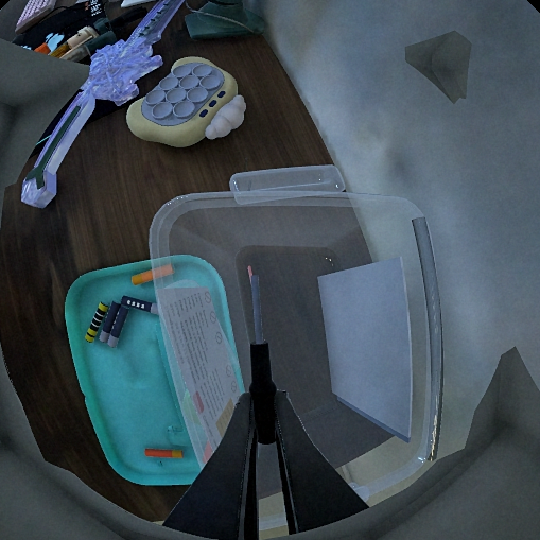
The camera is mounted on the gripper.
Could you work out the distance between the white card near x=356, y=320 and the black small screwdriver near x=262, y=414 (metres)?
0.146

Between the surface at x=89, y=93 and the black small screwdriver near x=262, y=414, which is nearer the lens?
black small screwdriver near x=262, y=414

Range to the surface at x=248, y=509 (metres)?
0.064

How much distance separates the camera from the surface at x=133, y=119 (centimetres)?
20.3

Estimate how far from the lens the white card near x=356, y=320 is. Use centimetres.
21.2

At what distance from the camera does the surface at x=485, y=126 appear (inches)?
4.2

